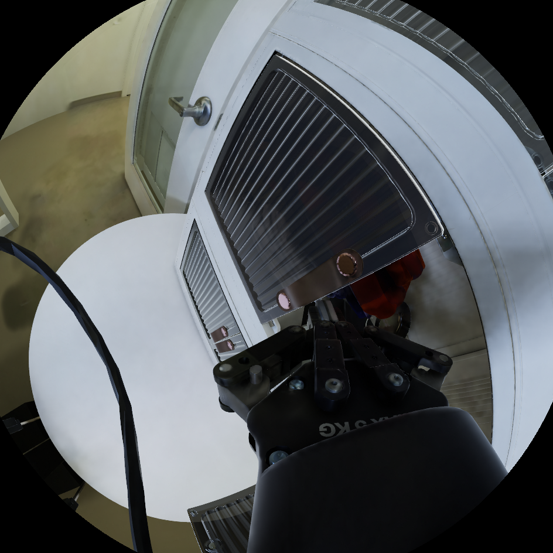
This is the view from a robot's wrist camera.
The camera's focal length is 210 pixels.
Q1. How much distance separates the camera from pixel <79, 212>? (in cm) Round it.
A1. It's 95 cm away.

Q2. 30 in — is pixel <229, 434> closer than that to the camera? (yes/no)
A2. Yes

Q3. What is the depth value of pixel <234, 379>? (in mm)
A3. Depth: 78 mm.

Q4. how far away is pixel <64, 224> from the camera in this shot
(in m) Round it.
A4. Close to 0.86 m.

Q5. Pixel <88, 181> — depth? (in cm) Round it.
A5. Somewhere near 104 cm.

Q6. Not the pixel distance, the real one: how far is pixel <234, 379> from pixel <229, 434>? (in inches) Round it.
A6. About 20 in apart.

